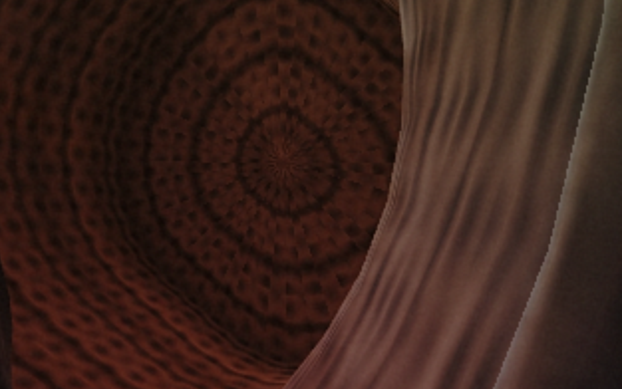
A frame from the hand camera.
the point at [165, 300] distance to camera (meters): 0.664
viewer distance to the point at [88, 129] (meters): 0.666
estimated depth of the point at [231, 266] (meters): 0.671
